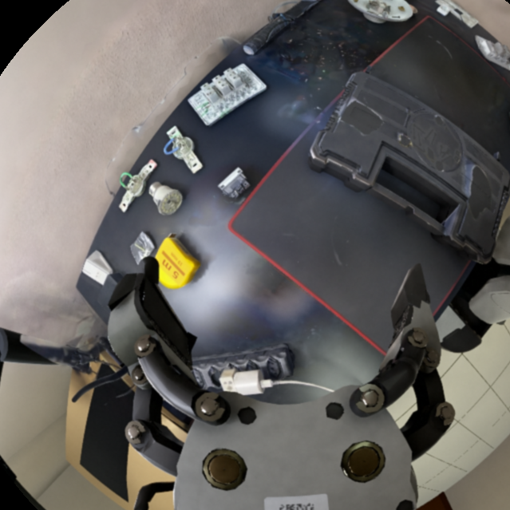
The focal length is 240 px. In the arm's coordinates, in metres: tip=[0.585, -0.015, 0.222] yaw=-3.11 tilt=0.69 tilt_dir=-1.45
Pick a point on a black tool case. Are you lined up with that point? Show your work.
Black tool case: at (431, 155)
Going straight down, the gripper lands at: (295, 248)
Offset right in the picture ≈ 0.197 m
Offset up in the picture ≈ 0.124 m
Picture right, in the arm's axes = (cos(yaw), sin(yaw)) = (cos(-3.11), sin(-3.11)) = (-1.000, -0.032)
Picture up, in the arm's axes = (-sin(yaw), cos(yaw)) = (0.032, -1.000)
Move = offset right * picture right + offset up * picture up = 0.197 * (-1.000, -0.032) + 0.124 * (0.032, -1.000) = (-0.193, -0.130) m
New position = tip + move = (0.585, -0.015) + (-0.193, -0.130) = (0.392, -0.145) m
Length of the move = sqrt((-0.193)^2 + (-0.130)^2) = 0.233 m
Lined up (within 0.02 m)? 0.233 >= 0.02, so no
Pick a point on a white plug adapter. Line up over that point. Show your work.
White plug adapter: at (238, 382)
Going straight down, the gripper lands at: (295, 248)
Offset right in the picture ≈ -0.087 m
Offset up in the picture ≈ -0.178 m
Picture right, in the arm's axes = (cos(yaw), sin(yaw)) = (cos(-3.11), sin(-3.11)) = (-1.000, -0.032)
Picture up, in the arm's axes = (-sin(yaw), cos(yaw)) = (0.032, -1.000)
Move = offset right * picture right + offset up * picture up = -0.087 * (-1.000, -0.032) + (-0.178) * (0.032, -1.000) = (0.081, 0.181) m
New position = tip + move = (0.585, -0.015) + (0.081, 0.181) = (0.666, 0.166) m
Length of the move = sqrt(0.081^2 + 0.181^2) = 0.198 m
Lined up already (within 0.02 m)? 0.198 >= 0.02, so no
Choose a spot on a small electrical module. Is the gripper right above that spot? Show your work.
Small electrical module: at (231, 191)
Going straight down, the gripper lands at: (295, 248)
Offset right in the picture ≈ -0.086 m
Offset up in the picture ≈ 0.089 m
Picture right, in the arm's axes = (cos(yaw), sin(yaw)) = (cos(-3.11), sin(-3.11)) = (-1.000, -0.032)
Picture up, in the arm's axes = (-sin(yaw), cos(yaw)) = (0.032, -1.000)
Move = offset right * picture right + offset up * picture up = -0.086 * (-1.000, -0.032) + 0.089 * (0.032, -1.000) = (0.089, -0.086) m
New position = tip + move = (0.585, -0.015) + (0.089, -0.086) = (0.674, -0.101) m
Length of the move = sqrt(0.089^2 + (-0.086)^2) = 0.124 m
Lined up (within 0.02 m)? 0.124 >= 0.02, so no
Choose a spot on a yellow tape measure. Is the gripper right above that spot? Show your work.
Yellow tape measure: at (176, 267)
Going straight down, the gripper lands at: (295, 248)
Offset right in the picture ≈ -0.174 m
Offset up in the picture ≈ -0.016 m
Picture right, in the arm's axes = (cos(yaw), sin(yaw)) = (cos(-3.11), sin(-3.11)) = (-1.000, -0.032)
Picture up, in the arm's axes = (-sin(yaw), cos(yaw)) = (0.032, -1.000)
Move = offset right * picture right + offset up * picture up = -0.174 * (-1.000, -0.032) + (-0.016) * (0.032, -1.000) = (0.173, 0.022) m
New position = tip + move = (0.585, -0.015) + (0.173, 0.022) = (0.758, 0.007) m
Length of the move = sqrt(0.173^2 + 0.022^2) = 0.174 m
Lined up (within 0.02 m)? 0.174 >= 0.02, so no
